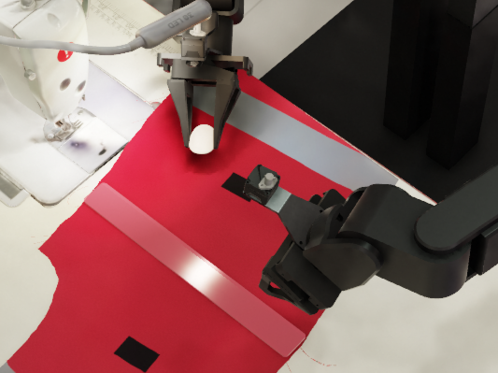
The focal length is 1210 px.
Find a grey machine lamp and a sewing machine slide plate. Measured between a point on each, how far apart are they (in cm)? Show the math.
Grey machine lamp: pixel (147, 34), depth ≈ 117.3 cm
Sewing machine slide plate: pixel (92, 148), depth ≈ 141.4 cm
Difference in the image plane ≈ 13.9 cm
Depth difference = 141.4 − 117.3 = 24.1 cm
Distance = √(difference in the image plane² + depth difference²) = √(13.9² + 24.1²) = 27.8 cm
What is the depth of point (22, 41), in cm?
119.2
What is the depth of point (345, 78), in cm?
215.2
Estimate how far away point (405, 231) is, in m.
1.04
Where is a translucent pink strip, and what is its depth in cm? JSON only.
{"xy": [238, 300], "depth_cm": 129.5}
